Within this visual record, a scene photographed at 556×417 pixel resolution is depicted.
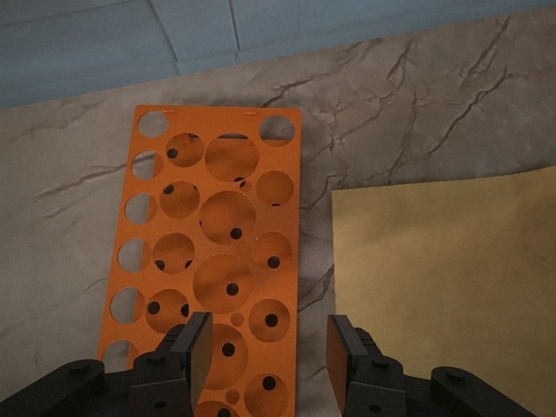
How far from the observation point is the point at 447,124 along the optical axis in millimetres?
282

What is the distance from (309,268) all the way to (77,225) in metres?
0.160

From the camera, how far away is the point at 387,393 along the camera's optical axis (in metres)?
0.084

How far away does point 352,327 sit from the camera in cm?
13.6

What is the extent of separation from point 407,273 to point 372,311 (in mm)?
34

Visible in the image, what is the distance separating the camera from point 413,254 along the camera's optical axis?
253 millimetres

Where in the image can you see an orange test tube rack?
(210, 271)

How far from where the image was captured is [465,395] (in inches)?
3.65

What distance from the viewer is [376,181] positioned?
270 millimetres

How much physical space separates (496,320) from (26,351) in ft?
0.965

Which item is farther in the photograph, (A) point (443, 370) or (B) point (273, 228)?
(B) point (273, 228)

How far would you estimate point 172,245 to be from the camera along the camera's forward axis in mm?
247

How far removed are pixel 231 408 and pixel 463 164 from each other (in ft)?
0.725

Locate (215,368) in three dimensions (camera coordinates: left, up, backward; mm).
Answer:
(37, -94, -226)

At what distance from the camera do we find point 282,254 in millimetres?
245

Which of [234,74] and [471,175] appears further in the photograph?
[234,74]

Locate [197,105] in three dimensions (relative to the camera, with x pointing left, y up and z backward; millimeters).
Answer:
(60, 77, -288)

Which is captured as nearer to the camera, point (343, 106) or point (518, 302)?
point (518, 302)
